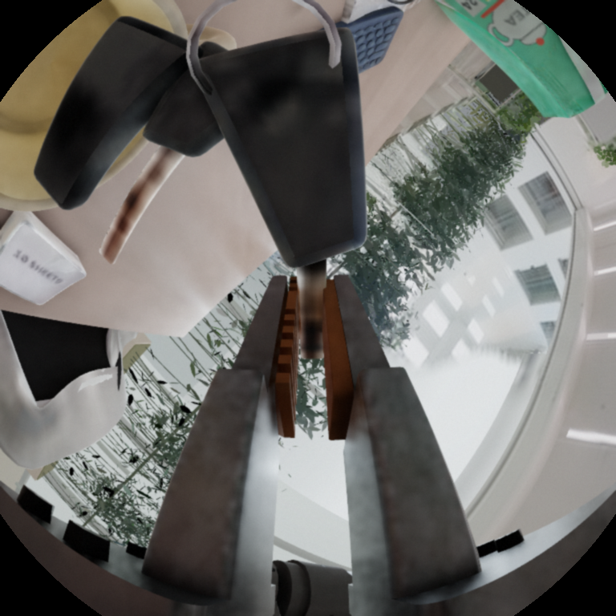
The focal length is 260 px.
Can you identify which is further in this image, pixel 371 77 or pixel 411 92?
pixel 411 92

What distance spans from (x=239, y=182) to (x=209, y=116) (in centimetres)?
35.3

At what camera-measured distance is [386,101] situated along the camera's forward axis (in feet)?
1.40

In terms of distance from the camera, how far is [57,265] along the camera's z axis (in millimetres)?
138

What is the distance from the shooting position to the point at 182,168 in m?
0.22

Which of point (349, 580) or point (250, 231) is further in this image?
point (250, 231)

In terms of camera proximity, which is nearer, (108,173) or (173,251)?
(108,173)

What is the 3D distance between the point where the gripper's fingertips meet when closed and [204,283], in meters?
0.61

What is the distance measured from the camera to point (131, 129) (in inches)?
1.56

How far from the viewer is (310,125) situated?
38 millimetres

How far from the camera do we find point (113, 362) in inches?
16.69

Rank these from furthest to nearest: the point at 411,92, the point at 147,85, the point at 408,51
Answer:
the point at 411,92 → the point at 408,51 → the point at 147,85

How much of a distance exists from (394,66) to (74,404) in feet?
2.54

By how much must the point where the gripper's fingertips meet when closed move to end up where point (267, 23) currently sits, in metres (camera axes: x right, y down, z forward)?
(-0.034, -0.232, 0.042)

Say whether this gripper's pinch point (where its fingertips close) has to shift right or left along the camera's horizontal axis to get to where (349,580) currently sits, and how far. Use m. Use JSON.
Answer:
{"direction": "right", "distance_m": 0.034}

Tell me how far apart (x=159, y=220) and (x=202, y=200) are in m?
0.07

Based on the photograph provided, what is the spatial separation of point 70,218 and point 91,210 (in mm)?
22

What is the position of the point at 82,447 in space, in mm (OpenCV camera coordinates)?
(-351, 218, 242)

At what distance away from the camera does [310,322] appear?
0.222ft

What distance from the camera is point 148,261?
1.030 ft

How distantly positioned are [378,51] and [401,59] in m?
0.13

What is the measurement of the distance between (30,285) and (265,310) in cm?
22.7

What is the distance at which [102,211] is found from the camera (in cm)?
17.0

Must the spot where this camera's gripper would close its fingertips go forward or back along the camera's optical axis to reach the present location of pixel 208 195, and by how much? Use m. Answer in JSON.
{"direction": "forward", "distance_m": 0.239}

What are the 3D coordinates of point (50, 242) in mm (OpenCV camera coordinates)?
(-193, -49, 117)

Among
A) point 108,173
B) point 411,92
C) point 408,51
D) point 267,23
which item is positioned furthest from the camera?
point 411,92

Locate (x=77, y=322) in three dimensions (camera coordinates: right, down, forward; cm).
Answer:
(-31.2, 1.9, 24.5)
